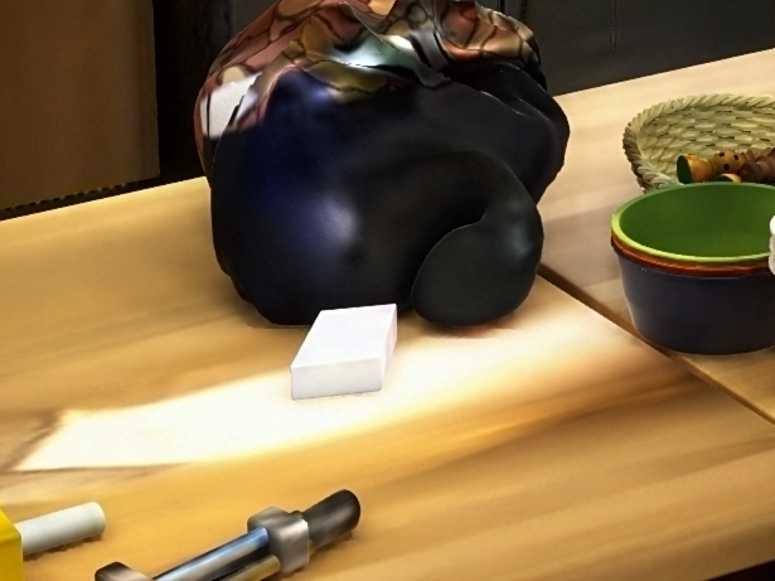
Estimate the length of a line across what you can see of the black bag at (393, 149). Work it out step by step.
Actual size ~ 24.8 cm
Edge pixels: (196, 147), (565, 152)
Size in pixels = sqrt((565 - 196)**2 + (152 - 147)**2) = 369 px
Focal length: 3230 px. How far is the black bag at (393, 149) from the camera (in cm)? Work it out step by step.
Depth = focal length * actual size / size in pixels = 3230 * 24.8 / 369 = 217.1 cm
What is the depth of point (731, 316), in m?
1.951
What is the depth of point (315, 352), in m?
1.939
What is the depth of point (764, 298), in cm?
194.9
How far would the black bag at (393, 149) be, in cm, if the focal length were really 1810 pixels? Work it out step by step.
Depth = focal length * actual size / size in pixels = 1810 * 24.8 / 369 = 121.6 cm
